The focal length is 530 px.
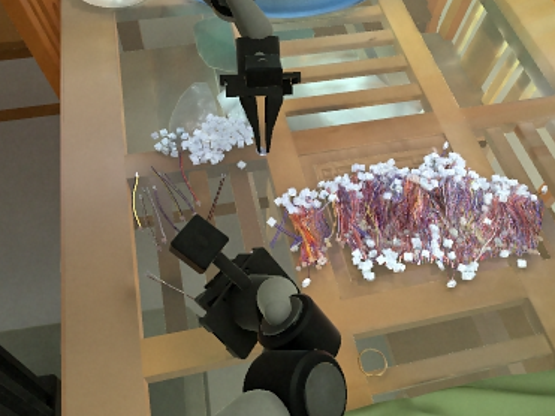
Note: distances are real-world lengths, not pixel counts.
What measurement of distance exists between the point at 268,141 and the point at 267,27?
14.1cm

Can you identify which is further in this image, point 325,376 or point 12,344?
point 12,344

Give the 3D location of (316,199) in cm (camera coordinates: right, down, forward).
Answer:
(5.3, -1.1, 71.9)

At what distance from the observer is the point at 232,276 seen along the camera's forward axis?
0.514 metres

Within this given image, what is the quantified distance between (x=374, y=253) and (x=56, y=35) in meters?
0.744

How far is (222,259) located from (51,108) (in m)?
1.289

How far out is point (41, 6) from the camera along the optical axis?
0.967 metres

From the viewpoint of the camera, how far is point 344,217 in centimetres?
71.7

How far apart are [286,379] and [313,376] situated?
20 mm

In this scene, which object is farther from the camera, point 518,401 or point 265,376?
point 518,401

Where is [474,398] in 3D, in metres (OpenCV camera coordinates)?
(0.208, 0.201, 0.552)

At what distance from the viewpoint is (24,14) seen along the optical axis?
2.737 feet

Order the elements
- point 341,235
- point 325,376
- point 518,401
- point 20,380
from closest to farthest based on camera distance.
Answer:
1. point 325,376
2. point 518,401
3. point 341,235
4. point 20,380

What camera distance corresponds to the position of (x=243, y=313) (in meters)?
0.516

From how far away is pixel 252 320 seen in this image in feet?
1.666

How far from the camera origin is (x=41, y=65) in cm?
91.4

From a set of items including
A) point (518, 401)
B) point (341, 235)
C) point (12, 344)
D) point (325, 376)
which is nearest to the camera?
point (325, 376)

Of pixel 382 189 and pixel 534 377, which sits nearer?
pixel 534 377

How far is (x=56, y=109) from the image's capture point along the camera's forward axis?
160.2 cm

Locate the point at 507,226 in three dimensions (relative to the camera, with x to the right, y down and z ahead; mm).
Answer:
(312, 26, 712)

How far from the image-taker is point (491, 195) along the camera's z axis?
72.4cm

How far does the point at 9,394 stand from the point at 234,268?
1.934ft

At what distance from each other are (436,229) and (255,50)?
0.325m
